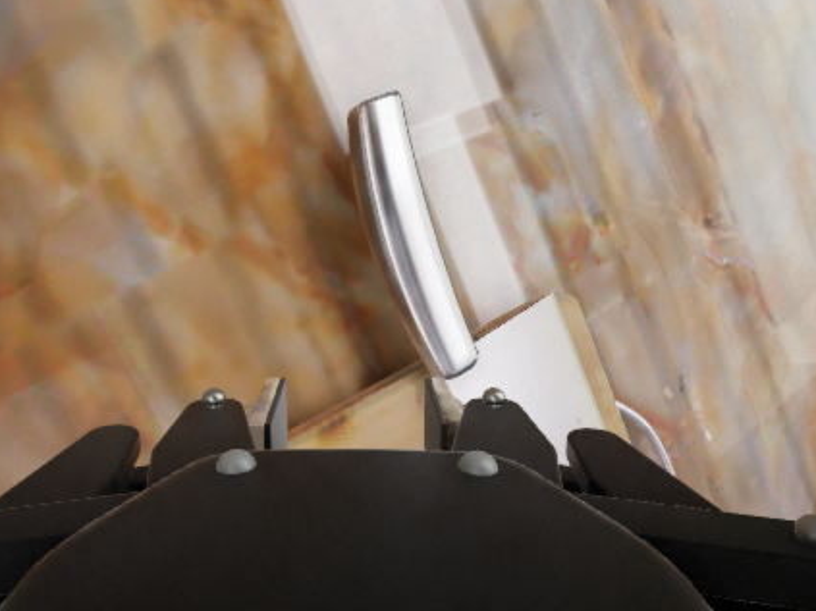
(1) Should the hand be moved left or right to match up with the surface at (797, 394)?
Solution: Pretty sure it's right.
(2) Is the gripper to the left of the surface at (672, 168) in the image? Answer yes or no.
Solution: yes
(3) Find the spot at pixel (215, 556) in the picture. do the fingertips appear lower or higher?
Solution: The fingertips are higher in the picture.
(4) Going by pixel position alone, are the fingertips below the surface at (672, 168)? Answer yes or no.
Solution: Yes.
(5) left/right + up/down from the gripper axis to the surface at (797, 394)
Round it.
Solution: It's 28 centimeters to the right and 7 centimeters down.
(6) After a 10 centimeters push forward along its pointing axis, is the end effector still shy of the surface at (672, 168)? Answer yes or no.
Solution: yes
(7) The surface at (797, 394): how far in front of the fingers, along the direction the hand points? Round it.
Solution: About 25 centimeters along the axis.
